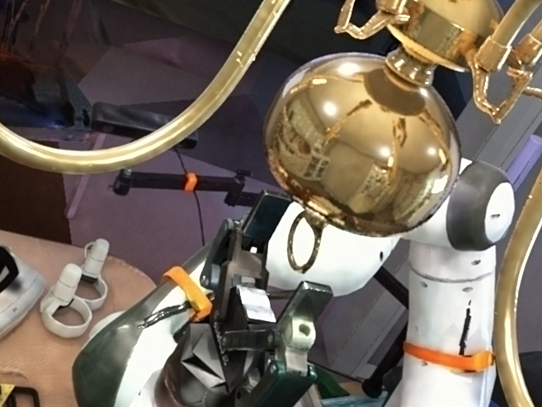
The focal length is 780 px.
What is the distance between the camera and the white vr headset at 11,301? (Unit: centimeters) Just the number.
135.3
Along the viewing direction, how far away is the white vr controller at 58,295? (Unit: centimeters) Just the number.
145.7
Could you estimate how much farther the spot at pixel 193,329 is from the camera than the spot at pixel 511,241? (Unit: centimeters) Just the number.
21.6
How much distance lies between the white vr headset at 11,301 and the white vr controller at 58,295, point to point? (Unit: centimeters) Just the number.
11.7
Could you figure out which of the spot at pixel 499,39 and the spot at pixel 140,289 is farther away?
spot at pixel 140,289
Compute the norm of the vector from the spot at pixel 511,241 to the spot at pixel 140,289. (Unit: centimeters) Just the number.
139.3
